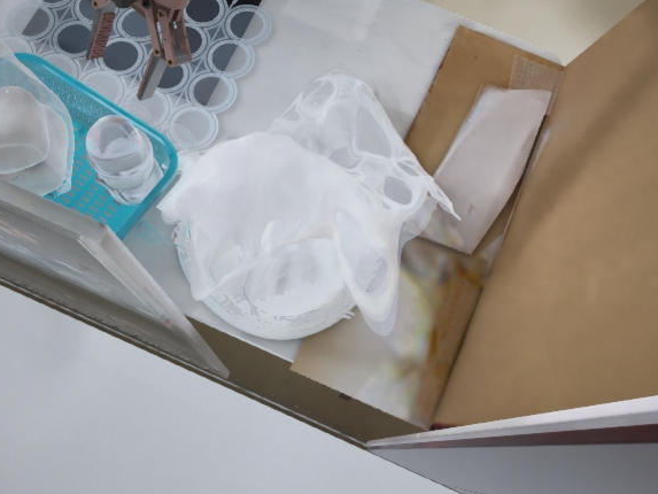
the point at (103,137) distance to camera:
78.5 cm
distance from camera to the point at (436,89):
96.0 cm
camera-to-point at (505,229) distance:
88.7 cm
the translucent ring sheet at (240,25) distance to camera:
97.9 cm
